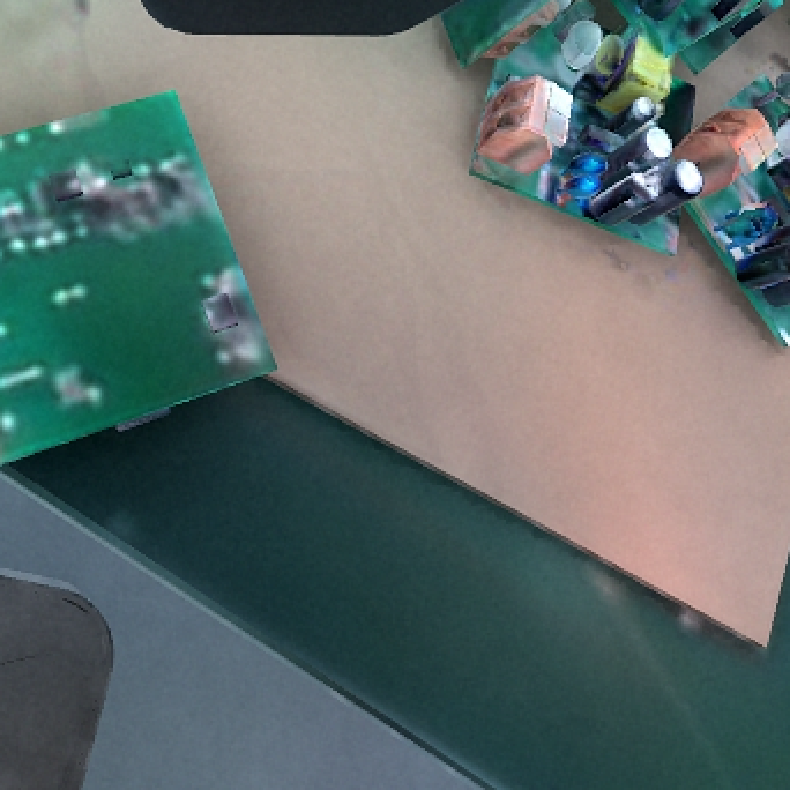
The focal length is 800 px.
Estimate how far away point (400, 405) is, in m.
0.141
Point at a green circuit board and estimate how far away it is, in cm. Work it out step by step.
Pixel: (98, 257)
Edges: (36, 127), (129, 428)
Apparent size = √((129 − 36)² + (428 − 127)²) = 315 px
True size ≈ 4.9 cm
Depth = focal length × true size ÷ apparent size = 800 × 4.9 ÷ 315 = 12.4 cm
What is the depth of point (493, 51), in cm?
15.7
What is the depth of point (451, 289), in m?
0.150
